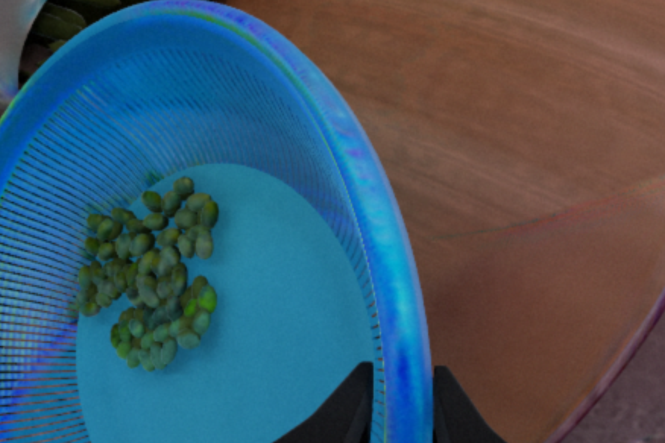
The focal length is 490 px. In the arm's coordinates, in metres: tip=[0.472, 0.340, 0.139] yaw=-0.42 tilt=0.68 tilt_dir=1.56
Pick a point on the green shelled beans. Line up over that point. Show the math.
Green shelled beans: at (158, 316)
Where the gripper would land: (478, 360)
Offset right in the image ≈ -0.150 m
Offset up in the image ≈ 0.011 m
Image right, in the arm's axes = (cos(yaw), sin(yaw)) = (cos(-0.42), sin(-0.42)) = (0.913, -0.408)
Image up, in the arm's axes = (-sin(yaw), cos(yaw)) = (0.408, 0.913)
Move = offset right × image right + offset up × image up = -0.150 × (0.913, -0.408) + 0.011 × (0.408, 0.913) = (-0.132, 0.071) m
Goal = tip + move = (0.472, 0.340) + (-0.132, 0.071) = (0.340, 0.411) m
Length of the move = √((-0.132)² + 0.071²) = 0.150 m
Already lined up (within 0.02 m)? 0.150 ≥ 0.02, so no
